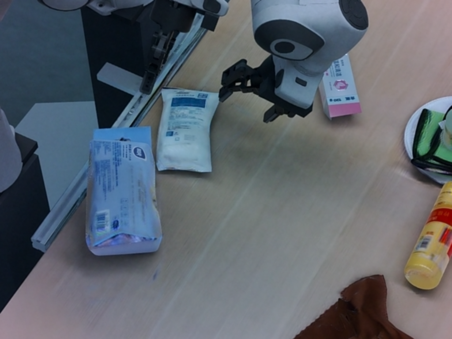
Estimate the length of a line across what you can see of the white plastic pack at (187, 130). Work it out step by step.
Real size ≈ 9.2 cm
Edge pixels: (158, 128), (209, 132)
Apparent size = √((209 - 158)² + (132 - 128)²) = 51 px
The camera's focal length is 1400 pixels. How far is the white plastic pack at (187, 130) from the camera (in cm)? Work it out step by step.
Distance = focal length × real size / apparent size = 1400 × 9.2 / 51 = 252.5 cm
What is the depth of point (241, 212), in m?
2.437
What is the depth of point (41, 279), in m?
2.365
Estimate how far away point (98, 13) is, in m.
2.750
